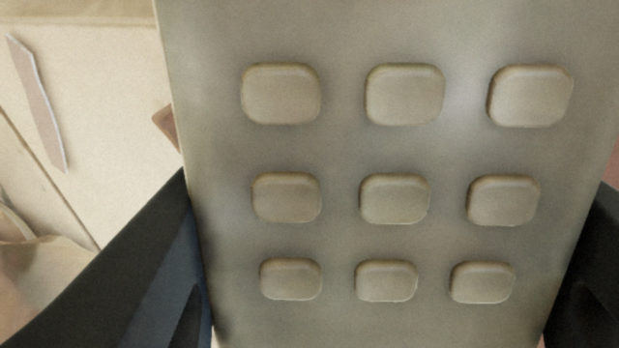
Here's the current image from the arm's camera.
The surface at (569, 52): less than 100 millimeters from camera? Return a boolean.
True

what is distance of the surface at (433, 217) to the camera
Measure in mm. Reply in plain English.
It's about 65 millimeters away.

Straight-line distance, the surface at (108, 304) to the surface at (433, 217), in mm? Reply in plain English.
Roughly 33 millimeters in a straight line.

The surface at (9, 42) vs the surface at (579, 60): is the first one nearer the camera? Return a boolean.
False

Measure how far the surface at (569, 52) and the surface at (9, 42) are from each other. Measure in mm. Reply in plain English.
About 345 millimeters apart.

